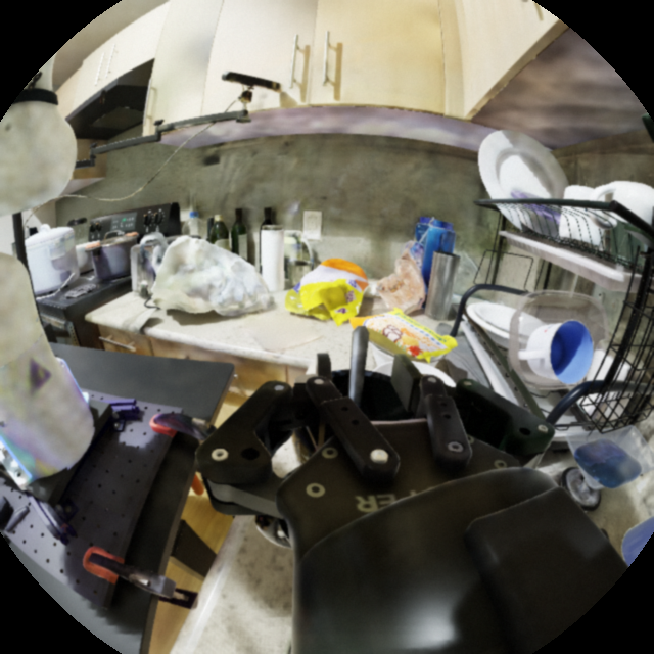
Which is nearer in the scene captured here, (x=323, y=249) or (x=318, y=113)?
(x=318, y=113)

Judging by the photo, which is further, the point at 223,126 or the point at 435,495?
the point at 223,126

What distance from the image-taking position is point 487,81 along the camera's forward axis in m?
0.30

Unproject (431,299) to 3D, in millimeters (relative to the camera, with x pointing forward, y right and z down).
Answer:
(701, 292, -76)

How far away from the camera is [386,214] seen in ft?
3.00

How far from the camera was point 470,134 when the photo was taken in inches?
22.92

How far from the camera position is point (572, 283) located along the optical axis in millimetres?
446

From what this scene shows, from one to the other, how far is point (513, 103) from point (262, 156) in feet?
2.98

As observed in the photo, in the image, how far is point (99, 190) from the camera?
1.09 meters

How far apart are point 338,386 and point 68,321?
923mm

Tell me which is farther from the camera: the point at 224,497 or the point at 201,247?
the point at 201,247

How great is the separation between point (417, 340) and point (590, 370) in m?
0.29

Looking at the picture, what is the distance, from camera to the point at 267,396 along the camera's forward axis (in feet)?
0.35

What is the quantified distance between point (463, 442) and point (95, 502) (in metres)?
0.36

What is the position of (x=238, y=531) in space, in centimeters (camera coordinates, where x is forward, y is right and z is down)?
(19.9, -8.8, 20.4)

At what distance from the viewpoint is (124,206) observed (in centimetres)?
110.9

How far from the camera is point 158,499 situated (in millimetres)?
218

